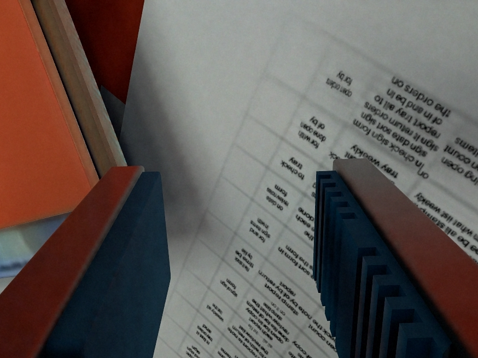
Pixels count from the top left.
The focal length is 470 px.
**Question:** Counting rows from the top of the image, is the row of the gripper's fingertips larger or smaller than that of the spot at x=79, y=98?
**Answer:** larger

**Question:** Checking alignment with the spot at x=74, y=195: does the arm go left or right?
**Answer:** left

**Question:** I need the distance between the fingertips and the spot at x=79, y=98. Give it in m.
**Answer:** 0.095

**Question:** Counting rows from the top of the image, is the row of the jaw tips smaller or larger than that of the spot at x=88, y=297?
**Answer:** smaller

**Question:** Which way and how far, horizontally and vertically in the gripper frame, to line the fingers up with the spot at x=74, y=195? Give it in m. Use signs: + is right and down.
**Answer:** -0.056, 0.023

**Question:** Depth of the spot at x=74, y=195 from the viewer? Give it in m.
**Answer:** 0.164

